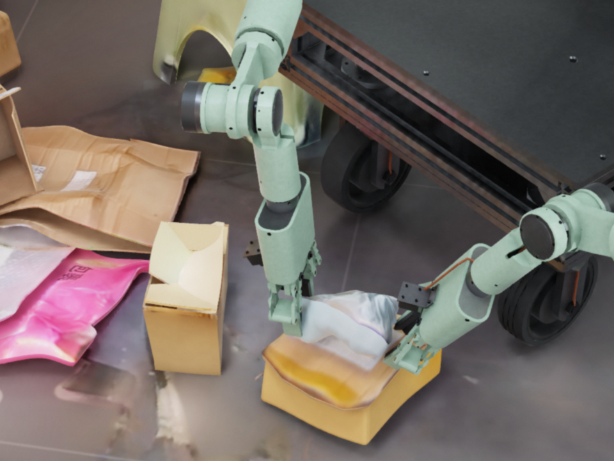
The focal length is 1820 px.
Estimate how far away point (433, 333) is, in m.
2.073
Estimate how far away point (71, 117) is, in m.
2.740
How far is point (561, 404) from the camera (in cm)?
231.9
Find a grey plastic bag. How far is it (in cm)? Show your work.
Position in the image: (371, 329)
Edges: (301, 313), (392, 328)
Apparent span = sqrt((392 - 301)**2 + (328 - 313)**2) = 92 px
Actual span ~ 11.2 cm
Depth = focal length * actual span / apparent span = 1820 * 11.2 / 92 = 221.6 cm
